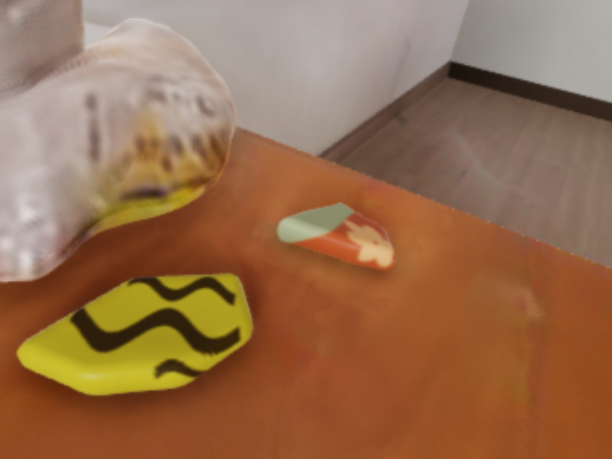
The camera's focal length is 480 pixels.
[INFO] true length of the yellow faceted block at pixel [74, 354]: 7.2 cm.
